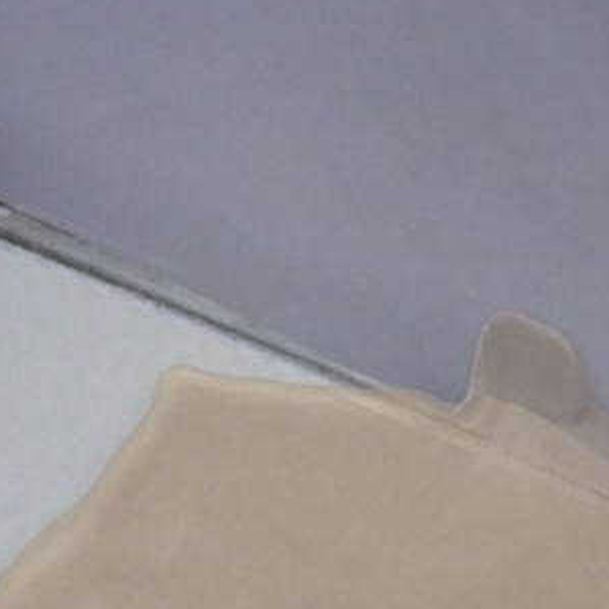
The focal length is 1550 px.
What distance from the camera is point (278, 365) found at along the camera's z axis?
1.094m

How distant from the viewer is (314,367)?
1.099 m

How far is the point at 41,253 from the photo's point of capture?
121.8 cm

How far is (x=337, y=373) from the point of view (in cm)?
108.4

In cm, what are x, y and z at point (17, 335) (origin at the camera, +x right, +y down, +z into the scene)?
(-20.4, 2.2, 112.5)

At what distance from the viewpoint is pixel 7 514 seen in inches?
39.40

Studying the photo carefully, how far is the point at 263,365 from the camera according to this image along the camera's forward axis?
42.51 inches

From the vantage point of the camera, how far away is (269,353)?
1.117m

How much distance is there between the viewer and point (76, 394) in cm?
107.6

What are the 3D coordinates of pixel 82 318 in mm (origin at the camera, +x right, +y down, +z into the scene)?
(-159, 11, 1132)

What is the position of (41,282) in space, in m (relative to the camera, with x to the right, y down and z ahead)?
(-0.193, -0.016, 1.165)

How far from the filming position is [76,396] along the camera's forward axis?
107.4 cm
